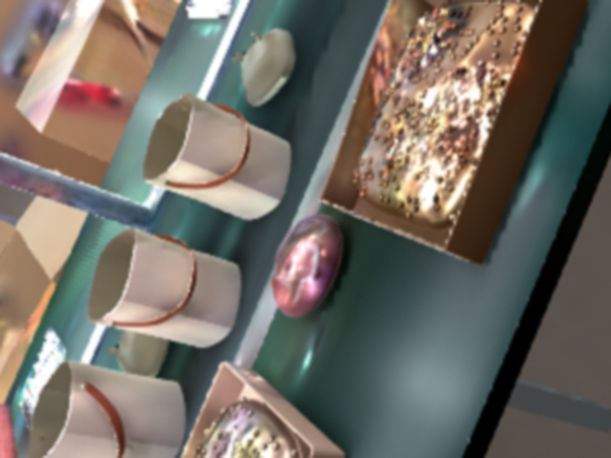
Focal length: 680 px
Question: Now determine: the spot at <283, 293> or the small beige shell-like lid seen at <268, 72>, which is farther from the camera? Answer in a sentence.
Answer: I think the small beige shell-like lid seen at <268, 72>.

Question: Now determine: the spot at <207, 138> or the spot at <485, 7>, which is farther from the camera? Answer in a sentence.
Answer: I think the spot at <207, 138>.

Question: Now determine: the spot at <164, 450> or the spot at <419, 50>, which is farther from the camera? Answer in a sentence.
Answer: I think the spot at <164, 450>.

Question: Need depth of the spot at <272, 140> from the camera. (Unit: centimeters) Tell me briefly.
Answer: Approximately 83.1 cm.

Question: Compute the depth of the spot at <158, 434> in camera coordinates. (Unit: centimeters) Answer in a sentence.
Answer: It's 81.0 cm away.

